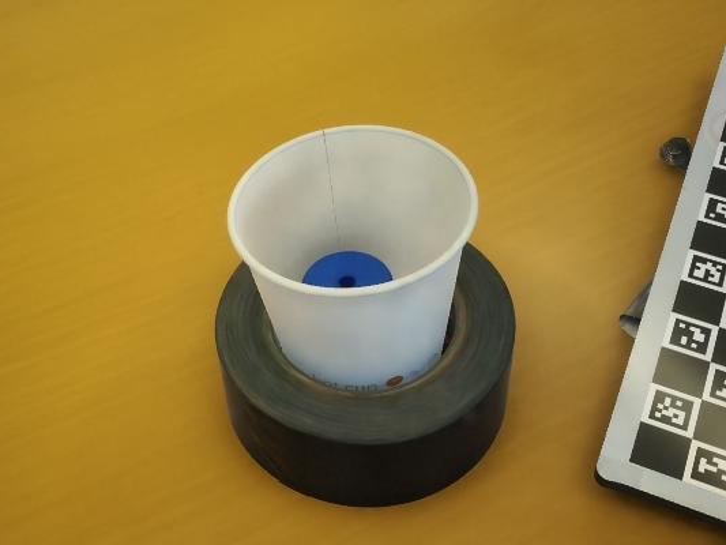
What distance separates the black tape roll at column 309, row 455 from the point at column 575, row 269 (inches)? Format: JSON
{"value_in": 6.8}

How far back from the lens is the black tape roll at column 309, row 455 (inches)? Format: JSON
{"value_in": 14.9}

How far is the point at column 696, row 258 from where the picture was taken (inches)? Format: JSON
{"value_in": 17.8}

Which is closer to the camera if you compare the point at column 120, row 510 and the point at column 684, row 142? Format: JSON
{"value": "point at column 120, row 510"}

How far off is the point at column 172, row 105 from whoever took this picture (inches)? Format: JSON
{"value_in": 23.0}

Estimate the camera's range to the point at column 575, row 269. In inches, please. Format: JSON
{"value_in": 18.9}

